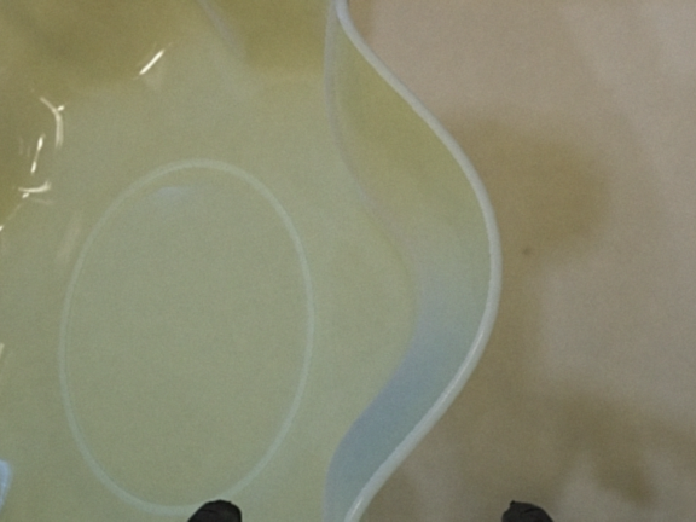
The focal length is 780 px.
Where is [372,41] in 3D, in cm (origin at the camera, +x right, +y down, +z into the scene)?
(0.6, -5.1, 18.2)

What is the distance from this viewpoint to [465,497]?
153mm

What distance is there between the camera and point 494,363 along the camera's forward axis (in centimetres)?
15.3

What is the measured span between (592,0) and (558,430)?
0.276ft

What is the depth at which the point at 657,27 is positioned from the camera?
14.5 cm

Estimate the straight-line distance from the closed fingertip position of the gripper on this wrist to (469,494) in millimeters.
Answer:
43

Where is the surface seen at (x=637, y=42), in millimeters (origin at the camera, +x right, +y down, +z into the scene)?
(55, -41, 147)

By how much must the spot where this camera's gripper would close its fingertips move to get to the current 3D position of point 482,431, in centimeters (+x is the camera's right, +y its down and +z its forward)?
(2.4, -1.0, 3.8)

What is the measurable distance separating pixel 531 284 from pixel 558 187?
0.064ft

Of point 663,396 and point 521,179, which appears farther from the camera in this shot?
point 521,179

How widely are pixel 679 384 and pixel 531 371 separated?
1.05 inches

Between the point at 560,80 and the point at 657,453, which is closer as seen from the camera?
the point at 657,453

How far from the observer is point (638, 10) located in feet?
0.48

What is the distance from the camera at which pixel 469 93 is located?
0.543 feet

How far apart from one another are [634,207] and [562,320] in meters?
0.03

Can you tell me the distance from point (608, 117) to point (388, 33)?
5.7cm

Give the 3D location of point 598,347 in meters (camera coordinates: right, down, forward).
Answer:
(0.046, 0.016, 0.143)

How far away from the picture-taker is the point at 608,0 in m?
0.15

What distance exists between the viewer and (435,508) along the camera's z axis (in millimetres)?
156

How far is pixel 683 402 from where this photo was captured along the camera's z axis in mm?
133

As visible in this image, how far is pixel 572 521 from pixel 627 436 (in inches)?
0.73

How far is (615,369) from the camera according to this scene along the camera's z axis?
0.14 meters
